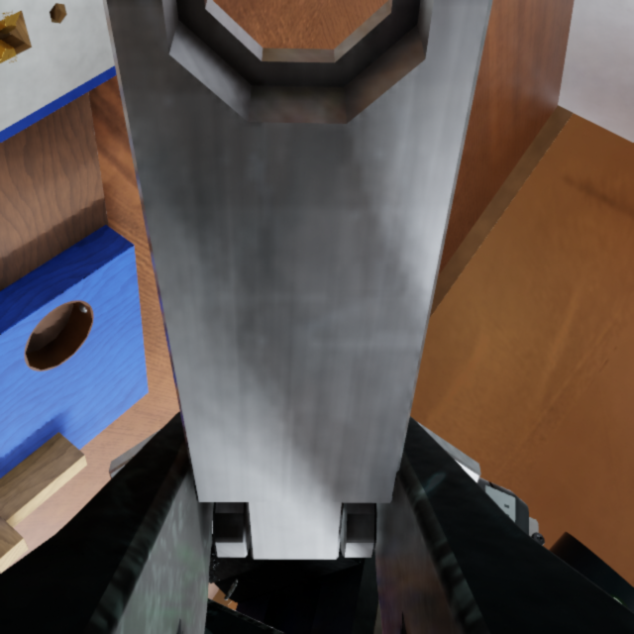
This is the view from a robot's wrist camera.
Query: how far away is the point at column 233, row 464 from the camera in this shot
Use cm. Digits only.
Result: 7.5
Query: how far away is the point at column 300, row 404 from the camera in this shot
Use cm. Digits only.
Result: 6.8
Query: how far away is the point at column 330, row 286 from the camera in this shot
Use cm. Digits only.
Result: 5.7
